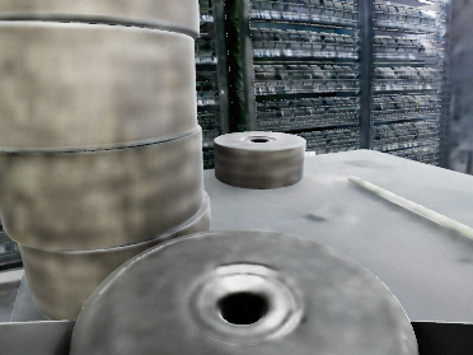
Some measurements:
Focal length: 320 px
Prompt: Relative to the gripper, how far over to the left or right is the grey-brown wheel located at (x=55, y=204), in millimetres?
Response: Left by 68 millimetres.

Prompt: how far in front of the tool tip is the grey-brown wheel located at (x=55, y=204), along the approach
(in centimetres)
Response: 1.3 centimetres.

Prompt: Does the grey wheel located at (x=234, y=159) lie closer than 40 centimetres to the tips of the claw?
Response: Yes.

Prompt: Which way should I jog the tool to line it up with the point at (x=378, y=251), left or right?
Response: Right.

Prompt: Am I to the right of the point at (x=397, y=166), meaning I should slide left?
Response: No.

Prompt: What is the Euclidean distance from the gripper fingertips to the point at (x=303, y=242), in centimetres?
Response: 4.7 centimetres.

